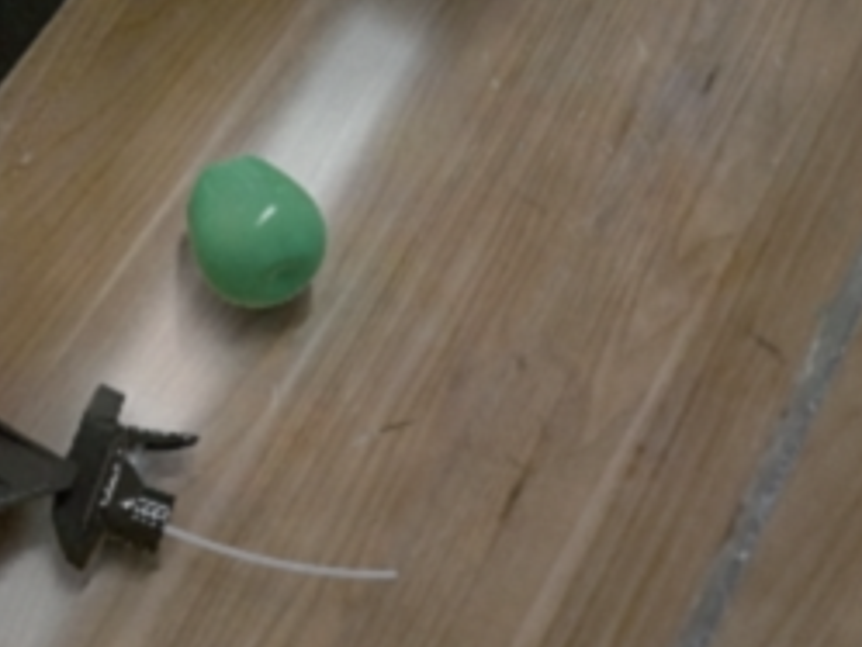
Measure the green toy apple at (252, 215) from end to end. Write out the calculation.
Actual span ~ 7.6 cm
Opposite edges: (238, 157), (275, 303)
Apparent span = sqrt((275 - 238)**2 + (303 - 157)**2) = 151 px
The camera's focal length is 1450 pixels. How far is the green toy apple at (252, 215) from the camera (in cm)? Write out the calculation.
Depth = focal length * actual span / apparent span = 1450 * 7.6 / 151 = 73.0 cm
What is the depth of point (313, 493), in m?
0.76
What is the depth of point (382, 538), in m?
0.76
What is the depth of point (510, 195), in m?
0.82
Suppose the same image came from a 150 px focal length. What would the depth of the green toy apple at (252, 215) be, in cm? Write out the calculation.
Depth = focal length * actual span / apparent span = 150 * 7.6 / 151 = 7.5 cm
